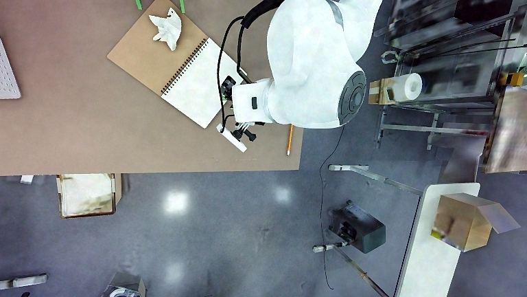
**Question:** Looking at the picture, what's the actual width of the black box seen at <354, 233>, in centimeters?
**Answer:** 37.3 cm

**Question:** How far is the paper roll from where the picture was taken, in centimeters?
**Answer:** 156.3 cm

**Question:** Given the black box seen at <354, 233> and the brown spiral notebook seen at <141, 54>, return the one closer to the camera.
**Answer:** the brown spiral notebook

